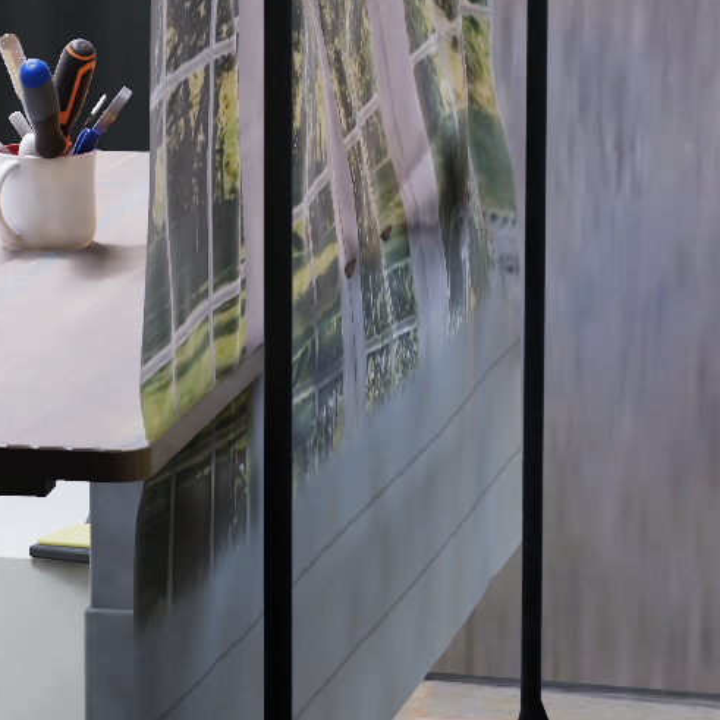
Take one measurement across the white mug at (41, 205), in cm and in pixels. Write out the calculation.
Physical size: about 8.8 cm
Edge pixels: (41, 158), (41, 252)
Apparent size = 252 - 158 = 94 px
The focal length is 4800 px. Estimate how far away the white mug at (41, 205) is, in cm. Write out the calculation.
Distance from the camera = focal length * physical size / apparent size = 4800 * 8.8 / 94 = 449.4 cm
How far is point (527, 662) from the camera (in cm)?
509.5
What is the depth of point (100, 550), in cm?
506.7
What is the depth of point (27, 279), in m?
4.282
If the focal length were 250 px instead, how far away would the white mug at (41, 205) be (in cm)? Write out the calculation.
Distance from the camera = focal length * physical size / apparent size = 250 * 8.8 / 94 = 23.4 cm
